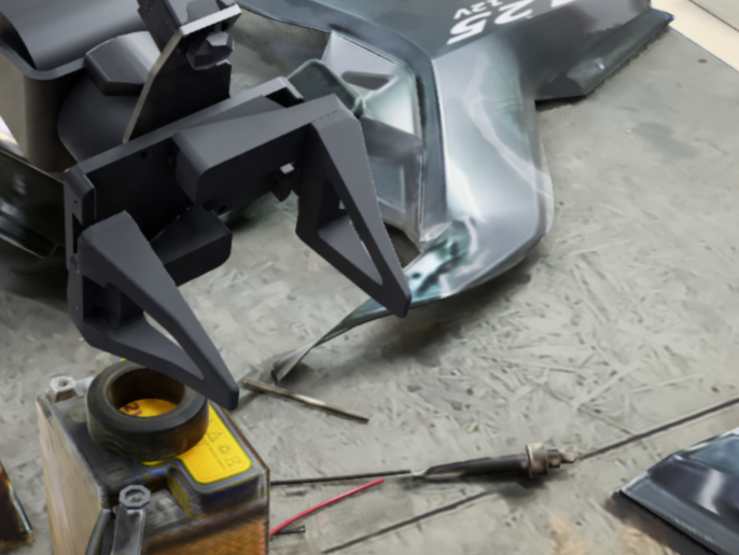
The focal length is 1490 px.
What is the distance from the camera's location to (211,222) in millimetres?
607

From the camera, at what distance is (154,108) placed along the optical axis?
1.840 ft

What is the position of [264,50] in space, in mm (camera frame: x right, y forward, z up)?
(-90, 1283, 195)

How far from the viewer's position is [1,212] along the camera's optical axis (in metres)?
0.949

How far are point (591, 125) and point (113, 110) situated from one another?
2.230 ft

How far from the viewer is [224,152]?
0.569 meters

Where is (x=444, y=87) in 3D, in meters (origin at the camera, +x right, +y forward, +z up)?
(0.055, 1.099, 0.140)

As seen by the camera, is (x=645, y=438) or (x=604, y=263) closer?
(x=645, y=438)

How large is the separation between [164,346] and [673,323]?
50.7 cm

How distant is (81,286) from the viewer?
1.828 feet

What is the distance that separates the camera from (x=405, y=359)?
94.5 cm

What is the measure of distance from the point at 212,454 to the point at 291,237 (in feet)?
1.306

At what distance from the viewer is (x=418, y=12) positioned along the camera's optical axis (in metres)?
1.184

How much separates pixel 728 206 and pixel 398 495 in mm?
407

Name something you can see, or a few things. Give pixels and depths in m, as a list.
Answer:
- thin metal rod [340, 410]: 0.895 m
- dark tapered cylinder [537, 454]: 0.849 m
- black tape roll [103, 396]: 0.669 m

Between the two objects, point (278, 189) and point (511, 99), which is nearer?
point (278, 189)

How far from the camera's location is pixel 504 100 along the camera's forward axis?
115.6cm

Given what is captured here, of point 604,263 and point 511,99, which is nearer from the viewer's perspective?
point 604,263
